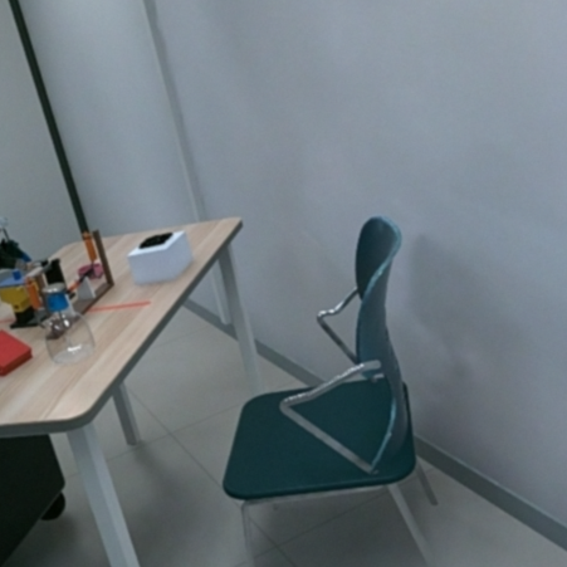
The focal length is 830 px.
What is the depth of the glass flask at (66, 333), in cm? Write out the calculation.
True size ≈ 11.4 cm
Opposite edges: (59, 310), (77, 364)
Size in the image = sqrt((77 - 59)^2 + (364 - 310)^2) = 57 px
Distance from the camera = focal length * true size / size in the image = 830 * 11.4 / 57 = 166.0 cm
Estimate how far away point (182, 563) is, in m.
2.157
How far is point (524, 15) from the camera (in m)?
1.444
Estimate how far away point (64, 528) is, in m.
2.443
